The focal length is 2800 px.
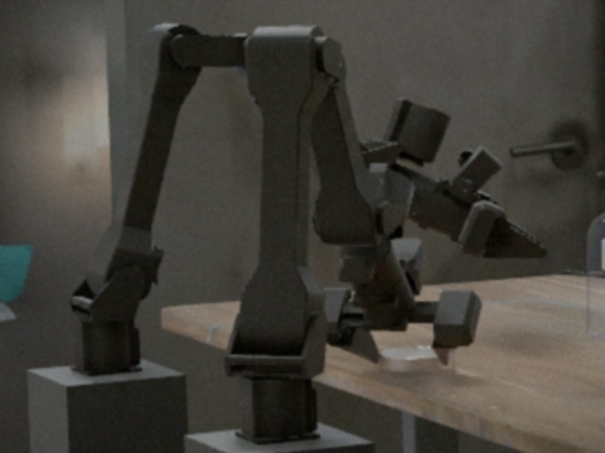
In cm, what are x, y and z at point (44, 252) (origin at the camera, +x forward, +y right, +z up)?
(482.0, -44.4, -4.4)

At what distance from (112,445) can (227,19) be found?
6.409 feet

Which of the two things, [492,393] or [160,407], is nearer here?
[492,393]

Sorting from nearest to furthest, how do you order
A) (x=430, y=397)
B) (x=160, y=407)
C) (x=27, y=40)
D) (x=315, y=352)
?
(x=315, y=352), (x=430, y=397), (x=160, y=407), (x=27, y=40)

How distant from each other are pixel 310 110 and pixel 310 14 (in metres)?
2.310

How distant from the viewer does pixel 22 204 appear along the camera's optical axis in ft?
15.740

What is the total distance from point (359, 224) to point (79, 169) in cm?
201.6

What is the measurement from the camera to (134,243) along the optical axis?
3120 mm

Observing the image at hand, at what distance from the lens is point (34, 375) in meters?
3.165

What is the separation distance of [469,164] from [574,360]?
276 mm

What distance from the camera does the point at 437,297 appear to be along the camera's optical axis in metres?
3.700

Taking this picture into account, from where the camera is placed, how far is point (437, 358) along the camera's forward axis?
3.068 m

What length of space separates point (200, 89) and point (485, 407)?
85.86 inches

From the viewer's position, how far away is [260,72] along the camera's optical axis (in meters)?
2.697

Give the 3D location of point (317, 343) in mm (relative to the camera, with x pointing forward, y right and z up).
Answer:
(2678, 14, -112)

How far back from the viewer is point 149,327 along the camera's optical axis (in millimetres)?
4931

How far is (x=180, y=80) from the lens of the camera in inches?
122.83

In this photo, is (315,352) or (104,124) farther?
(104,124)

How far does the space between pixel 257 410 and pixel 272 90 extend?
1.010 ft

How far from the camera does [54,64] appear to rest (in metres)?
4.800

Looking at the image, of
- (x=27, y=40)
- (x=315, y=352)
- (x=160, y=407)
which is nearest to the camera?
(x=315, y=352)

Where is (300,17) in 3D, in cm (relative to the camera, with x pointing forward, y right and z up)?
(499.8, -0.3, 37.4)

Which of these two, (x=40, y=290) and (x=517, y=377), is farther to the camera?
(x=40, y=290)
